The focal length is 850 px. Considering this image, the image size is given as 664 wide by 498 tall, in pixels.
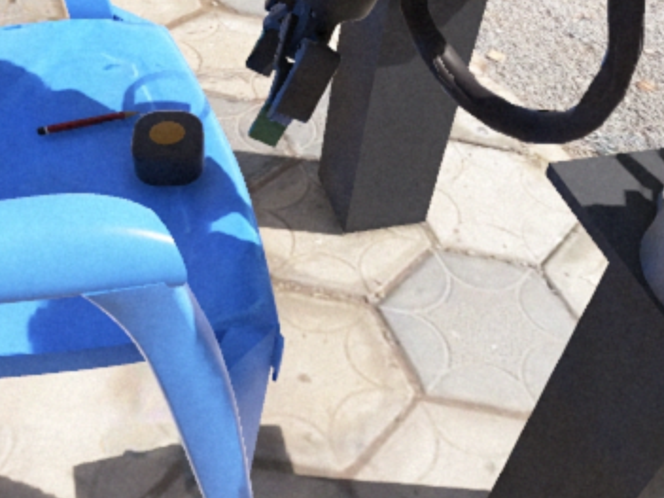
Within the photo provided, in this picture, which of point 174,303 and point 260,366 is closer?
point 174,303

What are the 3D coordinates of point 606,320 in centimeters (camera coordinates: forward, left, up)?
(69.7, -22.4, -5.9)

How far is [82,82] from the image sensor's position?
0.802 m

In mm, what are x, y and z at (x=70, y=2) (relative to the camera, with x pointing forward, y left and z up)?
(852, 264, 248)

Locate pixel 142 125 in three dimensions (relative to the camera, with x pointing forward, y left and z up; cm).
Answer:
(71.8, 16.1, 10.4)

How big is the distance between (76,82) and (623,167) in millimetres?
498

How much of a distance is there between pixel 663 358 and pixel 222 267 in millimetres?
339

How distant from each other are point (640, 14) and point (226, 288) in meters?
0.351

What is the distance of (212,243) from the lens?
0.675 meters

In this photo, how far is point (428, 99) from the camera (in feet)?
3.770

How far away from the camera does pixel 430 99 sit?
3.774 ft

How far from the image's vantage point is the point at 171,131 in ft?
2.339

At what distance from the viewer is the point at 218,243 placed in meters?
0.676

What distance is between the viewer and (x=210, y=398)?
56.2 cm

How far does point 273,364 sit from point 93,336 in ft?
0.451

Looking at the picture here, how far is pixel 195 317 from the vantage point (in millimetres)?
501

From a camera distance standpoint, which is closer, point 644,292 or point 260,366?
point 644,292

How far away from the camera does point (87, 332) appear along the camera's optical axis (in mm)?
590

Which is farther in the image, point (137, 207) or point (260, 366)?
point (260, 366)

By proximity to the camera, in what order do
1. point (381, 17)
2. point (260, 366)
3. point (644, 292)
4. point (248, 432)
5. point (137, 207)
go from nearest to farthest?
point (137, 207), point (644, 292), point (260, 366), point (248, 432), point (381, 17)

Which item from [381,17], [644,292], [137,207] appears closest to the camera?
[137,207]

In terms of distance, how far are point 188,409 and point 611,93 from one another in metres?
0.328

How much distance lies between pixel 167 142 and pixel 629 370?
0.416 meters
